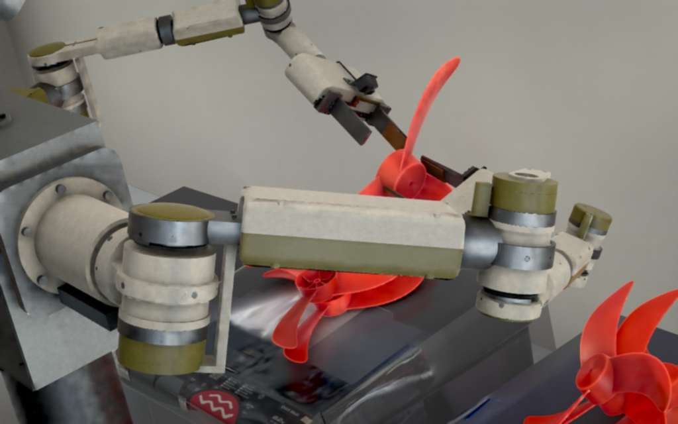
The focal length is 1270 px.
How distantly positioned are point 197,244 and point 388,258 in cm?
18.2

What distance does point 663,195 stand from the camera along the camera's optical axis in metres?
3.251

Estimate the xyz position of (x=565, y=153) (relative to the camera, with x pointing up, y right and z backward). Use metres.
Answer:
(0.161, 0.619, -3.474)

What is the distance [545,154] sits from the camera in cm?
353.9

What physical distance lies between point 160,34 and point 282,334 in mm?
544

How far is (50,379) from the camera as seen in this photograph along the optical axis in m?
1.442

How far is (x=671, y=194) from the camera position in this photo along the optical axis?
127.13 inches

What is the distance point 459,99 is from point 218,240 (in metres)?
2.603

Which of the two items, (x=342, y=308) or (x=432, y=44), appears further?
(x=432, y=44)

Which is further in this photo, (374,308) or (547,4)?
(547,4)

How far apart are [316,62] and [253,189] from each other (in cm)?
71.5

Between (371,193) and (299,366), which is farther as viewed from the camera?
(299,366)

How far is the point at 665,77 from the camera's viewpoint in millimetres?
3088

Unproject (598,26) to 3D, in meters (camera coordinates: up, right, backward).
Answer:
(0.468, 0.653, -3.193)

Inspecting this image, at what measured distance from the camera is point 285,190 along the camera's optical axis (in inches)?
49.02

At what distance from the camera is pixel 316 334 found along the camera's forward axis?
2220 mm

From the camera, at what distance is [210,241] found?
47.15 inches

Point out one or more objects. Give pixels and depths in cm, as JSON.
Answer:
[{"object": "red fan blade", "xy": [596, 342], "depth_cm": 198.0}]
